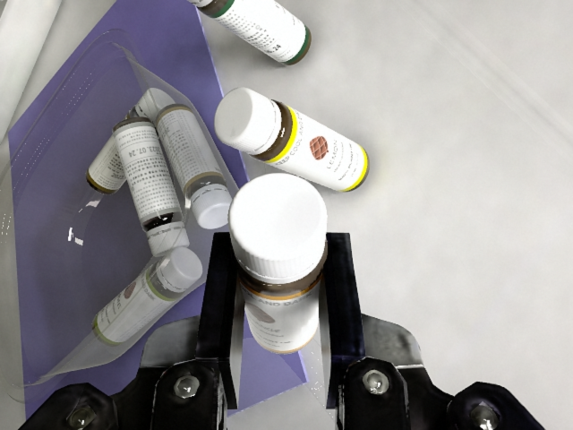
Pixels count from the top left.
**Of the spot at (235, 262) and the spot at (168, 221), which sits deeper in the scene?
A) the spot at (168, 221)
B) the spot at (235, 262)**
A) the spot at (168, 221)

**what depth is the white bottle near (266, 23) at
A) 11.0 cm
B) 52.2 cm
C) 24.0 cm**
C) 24.0 cm

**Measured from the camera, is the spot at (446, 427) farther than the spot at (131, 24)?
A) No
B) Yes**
A) No

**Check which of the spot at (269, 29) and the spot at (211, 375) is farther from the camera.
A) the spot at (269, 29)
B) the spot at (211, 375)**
A) the spot at (269, 29)

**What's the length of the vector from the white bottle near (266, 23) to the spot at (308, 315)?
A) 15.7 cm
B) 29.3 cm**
A) 15.7 cm

